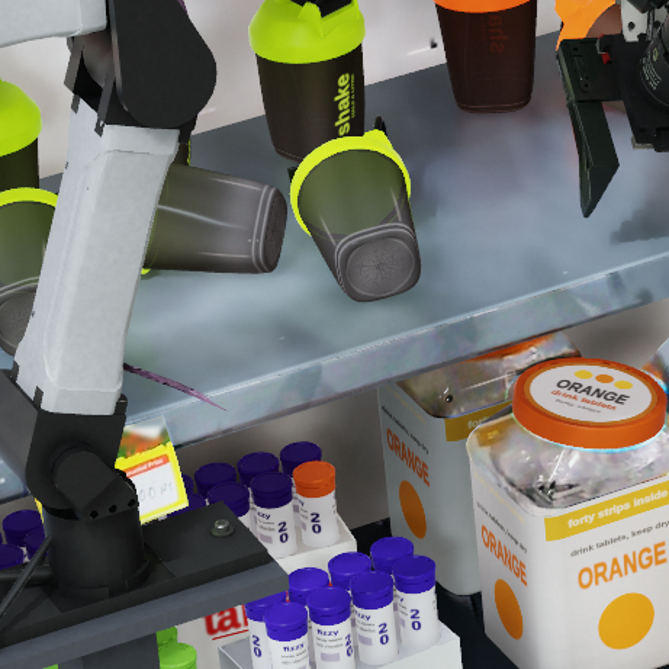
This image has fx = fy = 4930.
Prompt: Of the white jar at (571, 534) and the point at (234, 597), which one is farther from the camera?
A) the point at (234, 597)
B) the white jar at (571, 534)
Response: B

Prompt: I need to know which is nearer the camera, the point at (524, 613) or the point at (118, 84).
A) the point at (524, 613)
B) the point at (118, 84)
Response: B

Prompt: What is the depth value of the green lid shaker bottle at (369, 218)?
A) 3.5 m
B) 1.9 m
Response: A

